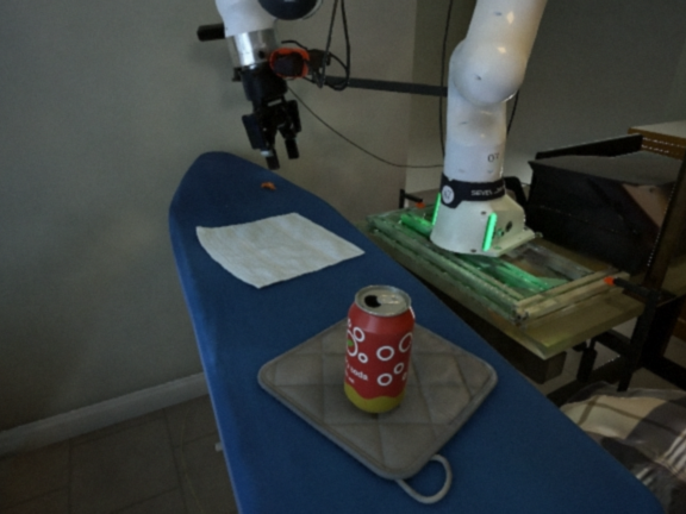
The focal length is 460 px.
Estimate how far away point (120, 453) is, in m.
1.513
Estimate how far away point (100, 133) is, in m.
1.265
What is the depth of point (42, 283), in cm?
134.7
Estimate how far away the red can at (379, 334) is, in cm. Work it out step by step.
Physical size ≈ 12.5 cm
Opposite edges: (375, 412), (383, 285)
Size in the image = √((383 - 375)² + (412 - 285)²) = 127 px
Depth = focal length × physical size / size in the image = 460 × 12.5 / 127 = 45.3 cm
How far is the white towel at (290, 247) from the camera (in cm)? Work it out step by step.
Physical size ≈ 24.1 cm
Opposite edges: (213, 259), (346, 240)
Size in the image = √((346 - 213)² + (259 - 240)²) = 134 px
Depth = focal length × physical size / size in the image = 460 × 24.1 / 134 = 82.7 cm
